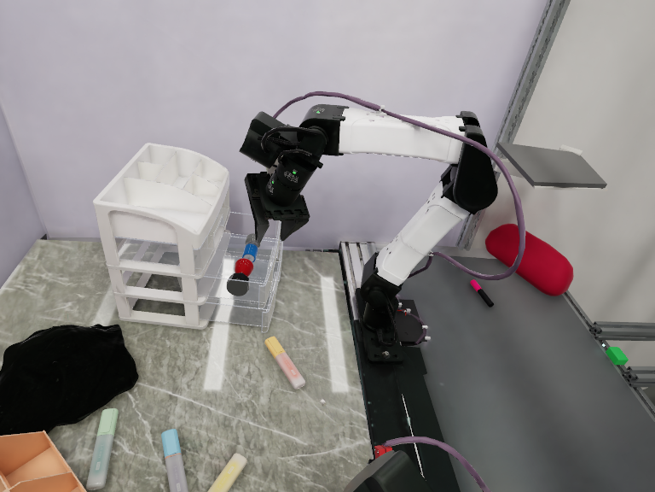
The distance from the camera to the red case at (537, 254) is 1.059 meters.
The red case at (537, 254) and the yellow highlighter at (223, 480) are 0.854 meters apart.
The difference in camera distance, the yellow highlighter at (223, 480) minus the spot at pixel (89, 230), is -0.446 meters.
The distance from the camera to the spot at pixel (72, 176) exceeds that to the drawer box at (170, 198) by 0.178 meters.
